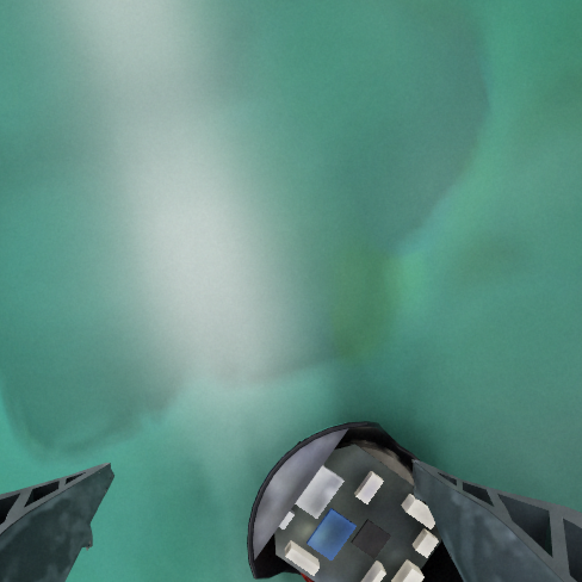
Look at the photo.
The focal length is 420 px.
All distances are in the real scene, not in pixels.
The vector from the point at x=22, y=112 to the point at x=475, y=505 has a length of twenty-one centimetres.
Along the optical axis, the point at x=384, y=100 is offset behind the point at x=475, y=505 by ten centimetres.
The point at x=22, y=112 has a depth from the camera of seventeen centimetres.
The 3D distance between the point at x=401, y=50 and the point at x=358, y=119 comes to three centimetres.
The point at x=167, y=76 and the point at x=384, y=100 are nine centimetres apart.
The z-distance from the camera to the point at x=358, y=119 is eighteen centimetres.
